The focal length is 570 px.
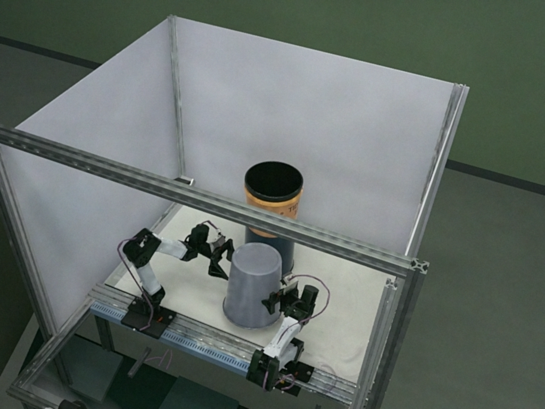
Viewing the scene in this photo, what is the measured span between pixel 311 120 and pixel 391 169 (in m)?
0.406

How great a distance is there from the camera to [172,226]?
2.806m

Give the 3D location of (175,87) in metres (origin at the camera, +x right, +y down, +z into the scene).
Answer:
(-0.442, -0.535, 2.630)

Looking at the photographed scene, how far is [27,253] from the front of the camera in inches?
77.99

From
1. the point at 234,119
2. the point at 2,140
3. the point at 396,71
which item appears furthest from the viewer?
the point at 234,119

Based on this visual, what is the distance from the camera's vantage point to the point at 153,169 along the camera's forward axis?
2694 millimetres

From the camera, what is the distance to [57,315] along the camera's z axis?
231.2 centimetres

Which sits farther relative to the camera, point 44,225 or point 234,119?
point 234,119

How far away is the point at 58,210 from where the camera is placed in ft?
6.931

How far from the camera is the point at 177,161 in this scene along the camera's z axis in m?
2.907

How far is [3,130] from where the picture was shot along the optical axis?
1.655 metres

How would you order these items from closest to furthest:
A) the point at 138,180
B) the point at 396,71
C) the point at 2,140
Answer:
the point at 138,180
the point at 2,140
the point at 396,71

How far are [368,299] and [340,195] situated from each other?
493mm

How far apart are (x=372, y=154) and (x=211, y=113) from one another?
780mm

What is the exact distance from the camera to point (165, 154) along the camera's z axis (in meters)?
2.763

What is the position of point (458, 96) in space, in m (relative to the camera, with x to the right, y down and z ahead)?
(0.687, -0.398, 2.121)

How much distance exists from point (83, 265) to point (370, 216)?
1.292 metres

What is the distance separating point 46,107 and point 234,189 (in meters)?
1.206

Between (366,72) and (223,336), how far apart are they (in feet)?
3.939

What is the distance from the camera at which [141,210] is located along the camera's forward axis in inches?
106.48

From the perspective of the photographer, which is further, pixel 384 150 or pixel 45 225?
pixel 384 150

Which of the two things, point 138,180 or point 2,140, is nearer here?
point 138,180

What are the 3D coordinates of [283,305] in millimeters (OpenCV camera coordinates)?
(41, 382, 2177)
